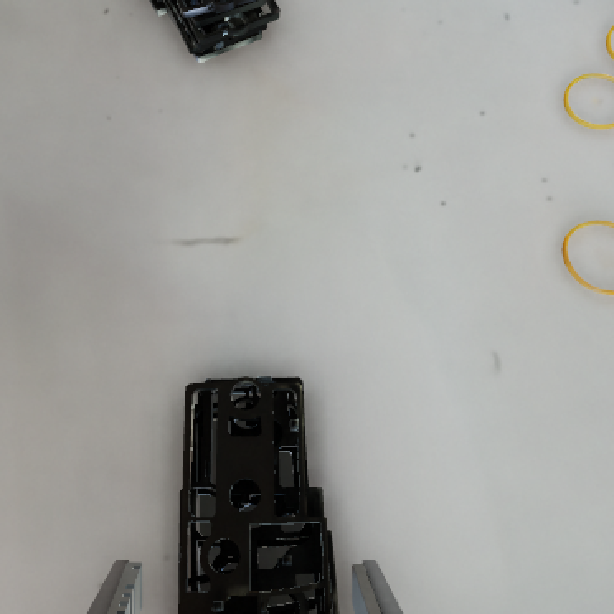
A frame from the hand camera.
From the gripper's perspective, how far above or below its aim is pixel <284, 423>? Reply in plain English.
Viewed through the wrist-mounted camera, pixel <284, 423> is displaced vertically from the gripper's boresight by 3.3 centimetres up.

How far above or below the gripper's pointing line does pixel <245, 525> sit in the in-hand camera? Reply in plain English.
In the gripper's own frame, pixel <245, 525>'s up/down displacement from the approach line is 0.6 centimetres up.

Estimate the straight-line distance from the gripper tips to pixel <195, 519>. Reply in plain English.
Pixel <195, 519> sits 2.9 centimetres from the gripper's fingertips.

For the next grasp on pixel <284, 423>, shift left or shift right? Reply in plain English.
Compared with the jaws, pixel <284, 423> is off to the right.

